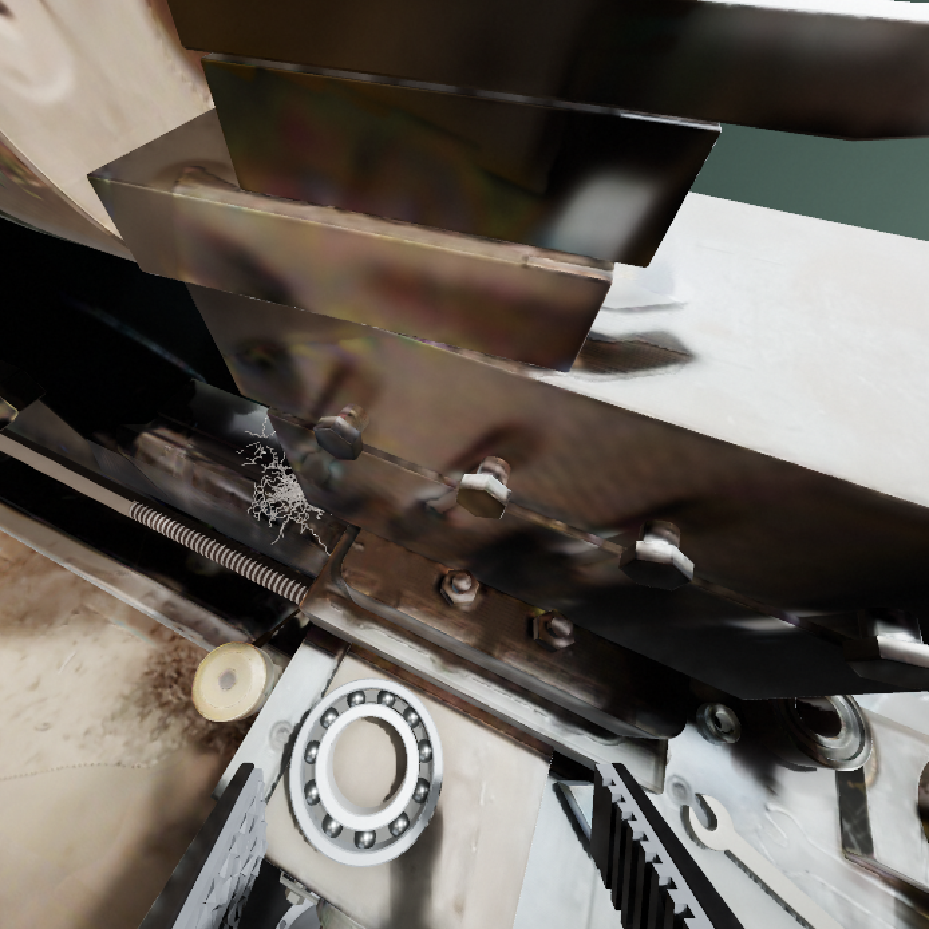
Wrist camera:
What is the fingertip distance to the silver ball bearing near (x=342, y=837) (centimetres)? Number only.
11
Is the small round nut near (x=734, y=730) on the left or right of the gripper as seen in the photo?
right
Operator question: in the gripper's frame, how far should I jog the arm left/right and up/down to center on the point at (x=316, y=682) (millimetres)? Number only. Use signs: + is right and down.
[-62, 49]
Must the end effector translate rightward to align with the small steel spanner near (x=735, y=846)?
Yes.
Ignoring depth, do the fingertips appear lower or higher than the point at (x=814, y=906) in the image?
Higher.
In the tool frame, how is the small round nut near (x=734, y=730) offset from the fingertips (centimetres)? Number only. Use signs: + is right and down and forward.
[17, 7, 11]
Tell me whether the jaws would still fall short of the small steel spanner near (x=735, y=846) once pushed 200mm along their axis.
No.
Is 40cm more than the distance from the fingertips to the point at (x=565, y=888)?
Yes.
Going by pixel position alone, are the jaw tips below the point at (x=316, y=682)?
Yes.
